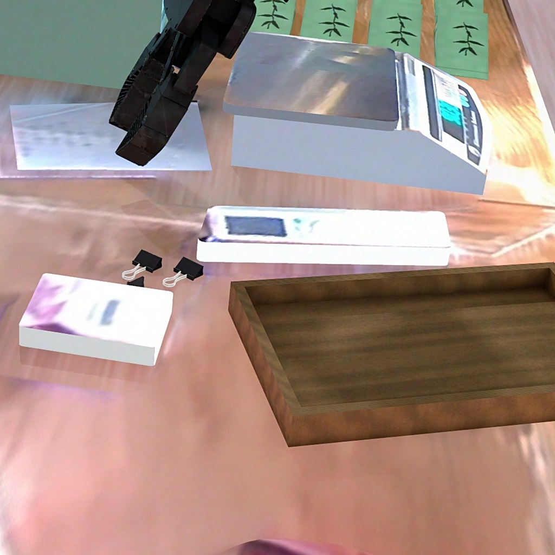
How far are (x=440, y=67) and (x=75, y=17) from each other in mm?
400

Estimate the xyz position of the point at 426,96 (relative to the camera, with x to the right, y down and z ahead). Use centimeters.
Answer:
(13.8, -16.7, 122.7)

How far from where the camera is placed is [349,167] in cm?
116.6

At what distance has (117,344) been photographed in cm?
89.5

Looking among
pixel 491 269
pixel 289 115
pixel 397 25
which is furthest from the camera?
pixel 397 25

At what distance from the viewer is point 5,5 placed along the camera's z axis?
4.113 ft

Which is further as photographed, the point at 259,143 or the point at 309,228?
the point at 259,143

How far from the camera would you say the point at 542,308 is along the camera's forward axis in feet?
3.289

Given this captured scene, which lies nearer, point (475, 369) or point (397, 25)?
point (475, 369)

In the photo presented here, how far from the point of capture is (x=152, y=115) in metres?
1.063

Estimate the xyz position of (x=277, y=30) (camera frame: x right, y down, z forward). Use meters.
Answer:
(0.000, -0.269, 1.443)

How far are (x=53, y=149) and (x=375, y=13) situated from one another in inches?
18.90

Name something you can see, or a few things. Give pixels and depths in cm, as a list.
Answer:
- green packet (450, 32): 146.4 cm
- long white box (321, 225): 106.0 cm
- small white box (77, 302): 93.0 cm
- black binder clip (155, 263): 100.5 cm
- digital weighing scale (355, 85): 119.9 cm
- wooden tray (315, 293): 97.5 cm

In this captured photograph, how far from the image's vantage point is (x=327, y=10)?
148.0 cm

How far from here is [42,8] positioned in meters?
1.252

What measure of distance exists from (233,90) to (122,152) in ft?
0.417

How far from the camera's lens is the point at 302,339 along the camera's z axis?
93.4 centimetres

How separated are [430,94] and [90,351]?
48.5cm
